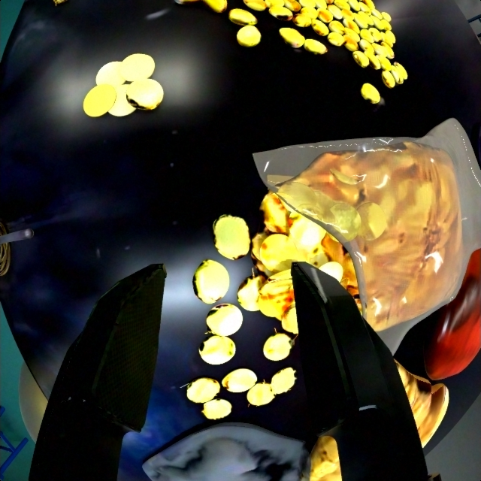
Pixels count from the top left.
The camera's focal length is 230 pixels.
Q: my fingertips and the point at x=246, y=173: how far apart? Answer in cm. Tell me briefly.
A: The point at x=246, y=173 lies roughly 13.2 cm from the fingertips.
Q: With 29 cm more along my pointing direction, would I still be short of the point at x=116, y=134?
A: Nope
Q: So is the point at x=305, y=88 left of the fingers, or right of them? Tell me briefly.
A: Horizontally, the point at x=305, y=88 is offset from the gripper to the right.
Q: What advance is still needed to bring the fingertips level with the point at x=305, y=88? Answer in cm. Tell me briefly.
A: Along the tool axis, the point at x=305, y=88 sits beyond the tool tip by 19.4 cm.
Q: is the gripper right of the point at x=116, y=134
A: Yep
